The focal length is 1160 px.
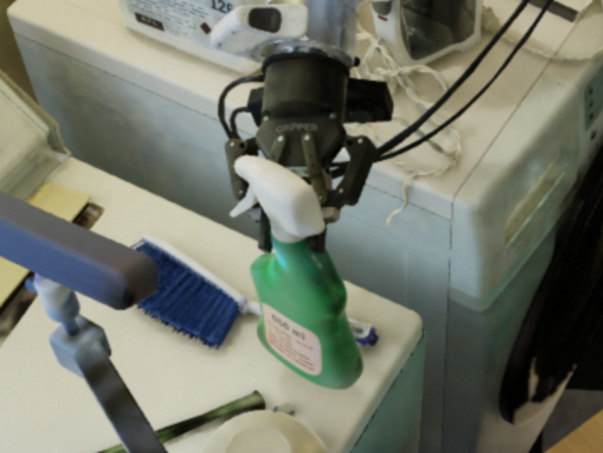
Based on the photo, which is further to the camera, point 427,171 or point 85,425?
point 427,171

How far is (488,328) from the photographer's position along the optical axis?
4.549ft

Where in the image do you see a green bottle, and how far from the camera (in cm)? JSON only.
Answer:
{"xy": [291, 332], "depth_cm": 111.1}

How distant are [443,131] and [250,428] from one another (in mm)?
424

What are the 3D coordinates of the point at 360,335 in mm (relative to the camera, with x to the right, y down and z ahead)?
(62, 115, 1218)

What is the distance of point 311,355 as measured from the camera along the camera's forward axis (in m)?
1.11

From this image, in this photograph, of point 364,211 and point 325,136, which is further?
point 364,211

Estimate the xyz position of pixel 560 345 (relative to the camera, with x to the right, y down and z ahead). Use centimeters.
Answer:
(40.1, 18.4, 178.9)

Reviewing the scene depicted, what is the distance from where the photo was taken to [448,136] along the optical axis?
1303 millimetres

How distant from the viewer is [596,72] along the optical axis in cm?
137.0

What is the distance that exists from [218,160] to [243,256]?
194mm

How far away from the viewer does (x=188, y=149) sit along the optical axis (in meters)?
1.49

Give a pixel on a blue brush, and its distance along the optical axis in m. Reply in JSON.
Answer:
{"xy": [184, 299], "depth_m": 1.249}

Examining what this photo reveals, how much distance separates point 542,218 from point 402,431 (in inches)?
12.07

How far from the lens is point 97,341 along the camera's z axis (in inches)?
33.13

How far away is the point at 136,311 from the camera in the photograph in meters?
1.28

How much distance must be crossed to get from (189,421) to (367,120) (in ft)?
1.16

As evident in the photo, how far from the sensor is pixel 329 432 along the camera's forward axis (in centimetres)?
116.8

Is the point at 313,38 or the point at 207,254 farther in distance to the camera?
the point at 207,254
